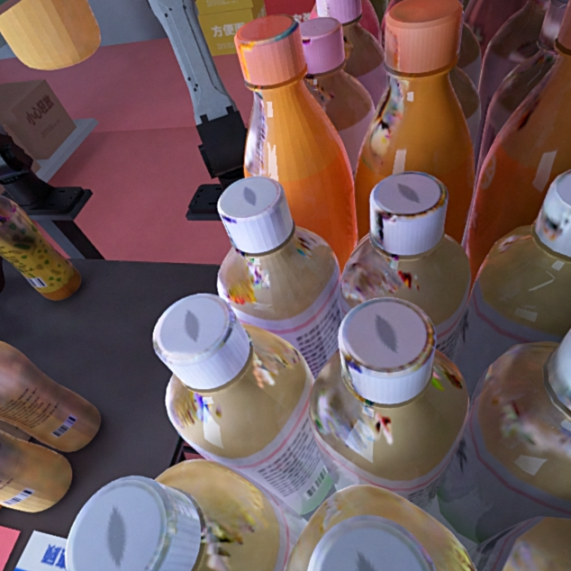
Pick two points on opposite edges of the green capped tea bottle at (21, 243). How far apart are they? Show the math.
True size: about 6.1 cm
Edge pixels: (6, 260), (37, 228)
Apparent size = sqrt((37 - 6)^2 + (260 - 228)^2) = 45 px
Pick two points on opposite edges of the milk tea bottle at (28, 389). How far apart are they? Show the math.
True size: about 6.2 cm
Edge pixels: (13, 425), (38, 368)
Apparent size = sqrt((38 - 13)^2 + (425 - 368)^2) = 62 px
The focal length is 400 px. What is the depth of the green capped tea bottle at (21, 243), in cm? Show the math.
Distance from the camera = focal length * true size / apparent size = 400 * 6.1 / 45 = 54.2 cm
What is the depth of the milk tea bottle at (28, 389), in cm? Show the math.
Distance from the camera = focal length * true size / apparent size = 400 * 6.2 / 62 = 40.0 cm
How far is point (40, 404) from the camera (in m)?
0.415
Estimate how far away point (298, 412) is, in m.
0.170
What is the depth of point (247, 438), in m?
0.155
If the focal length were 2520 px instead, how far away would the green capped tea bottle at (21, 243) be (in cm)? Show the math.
Distance from the camera = focal length * true size / apparent size = 2520 * 6.1 / 45 = 341.6 cm
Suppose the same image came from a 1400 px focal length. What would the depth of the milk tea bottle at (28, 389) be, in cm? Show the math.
Distance from the camera = focal length * true size / apparent size = 1400 * 6.2 / 62 = 140.0 cm
